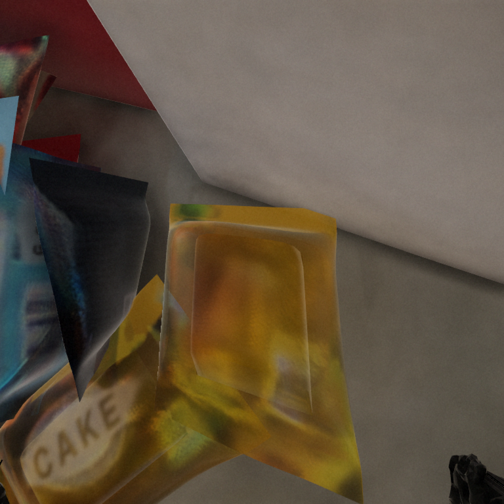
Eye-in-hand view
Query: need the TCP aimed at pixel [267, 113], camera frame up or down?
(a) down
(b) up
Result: b
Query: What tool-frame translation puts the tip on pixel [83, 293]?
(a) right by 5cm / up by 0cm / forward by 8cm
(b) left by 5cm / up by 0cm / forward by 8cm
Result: b
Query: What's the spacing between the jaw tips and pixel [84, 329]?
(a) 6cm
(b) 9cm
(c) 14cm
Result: b
